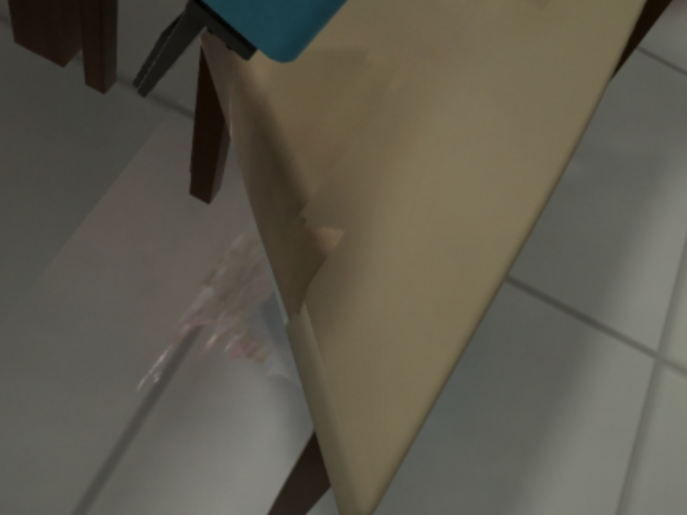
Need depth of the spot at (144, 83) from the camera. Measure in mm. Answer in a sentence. The depth is 342 mm.
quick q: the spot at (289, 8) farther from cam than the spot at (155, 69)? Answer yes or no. No.
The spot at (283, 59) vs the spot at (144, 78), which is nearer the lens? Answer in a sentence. I'd say the spot at (283, 59).
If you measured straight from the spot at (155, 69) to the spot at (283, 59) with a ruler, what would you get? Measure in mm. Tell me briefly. Around 74 mm, point to point.
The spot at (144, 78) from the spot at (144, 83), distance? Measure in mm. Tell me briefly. About 2 mm, straight-line.
